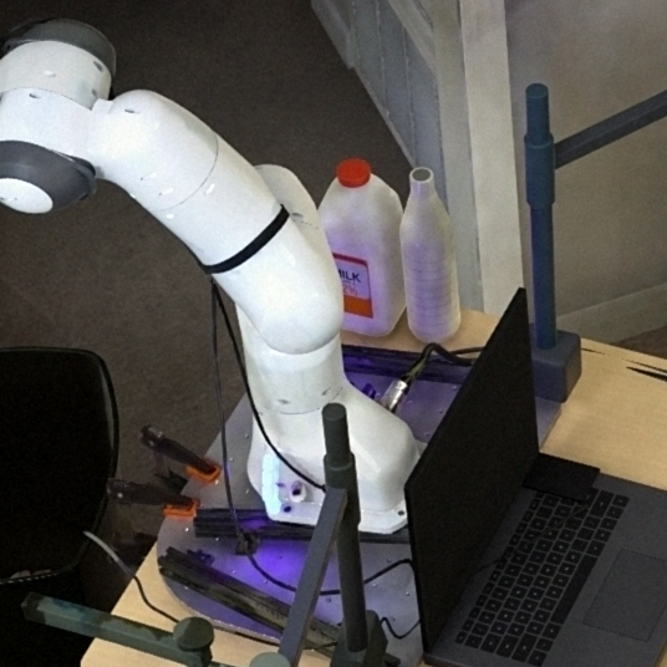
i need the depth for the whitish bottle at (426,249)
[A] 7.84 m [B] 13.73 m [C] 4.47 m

[C] 4.47 m

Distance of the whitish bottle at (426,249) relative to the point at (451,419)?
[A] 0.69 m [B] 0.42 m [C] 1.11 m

[B] 0.42 m

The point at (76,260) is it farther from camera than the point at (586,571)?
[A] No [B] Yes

[B] Yes

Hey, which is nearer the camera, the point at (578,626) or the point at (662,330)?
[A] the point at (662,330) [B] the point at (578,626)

[B] the point at (578,626)

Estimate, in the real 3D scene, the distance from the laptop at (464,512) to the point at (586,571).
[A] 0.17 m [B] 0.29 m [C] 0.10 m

[A] 0.17 m

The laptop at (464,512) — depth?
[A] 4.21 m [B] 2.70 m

[A] 4.21 m

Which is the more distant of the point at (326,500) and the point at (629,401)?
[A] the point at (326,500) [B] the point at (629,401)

[B] the point at (629,401)

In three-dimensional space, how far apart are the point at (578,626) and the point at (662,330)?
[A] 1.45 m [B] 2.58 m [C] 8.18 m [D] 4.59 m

[A] 1.45 m

